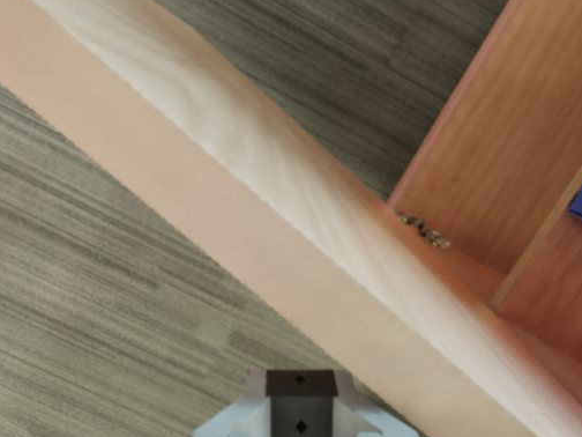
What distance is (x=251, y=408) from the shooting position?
0.460 feet

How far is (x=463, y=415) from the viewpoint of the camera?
0.140m

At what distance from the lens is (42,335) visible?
105.2 centimetres

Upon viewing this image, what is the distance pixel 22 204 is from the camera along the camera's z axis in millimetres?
993

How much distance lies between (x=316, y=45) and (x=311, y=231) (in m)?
0.866

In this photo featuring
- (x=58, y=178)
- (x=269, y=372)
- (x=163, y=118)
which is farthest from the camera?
(x=58, y=178)

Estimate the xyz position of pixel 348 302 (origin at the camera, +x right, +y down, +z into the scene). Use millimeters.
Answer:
(13, 19, 132)

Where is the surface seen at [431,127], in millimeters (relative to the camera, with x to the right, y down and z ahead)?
(241, -156, 994)

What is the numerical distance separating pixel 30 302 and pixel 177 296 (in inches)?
10.56

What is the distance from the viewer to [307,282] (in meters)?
0.130

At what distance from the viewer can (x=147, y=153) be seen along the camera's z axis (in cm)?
12.2

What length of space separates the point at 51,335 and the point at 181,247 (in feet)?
0.985

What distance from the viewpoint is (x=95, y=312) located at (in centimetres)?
104.6

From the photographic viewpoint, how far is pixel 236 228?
127 mm

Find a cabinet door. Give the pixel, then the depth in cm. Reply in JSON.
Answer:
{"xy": [179, 93], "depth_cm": 16.3}

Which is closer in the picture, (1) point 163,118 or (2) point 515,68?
(1) point 163,118

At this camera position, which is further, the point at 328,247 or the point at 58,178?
the point at 58,178

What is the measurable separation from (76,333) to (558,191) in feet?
2.896
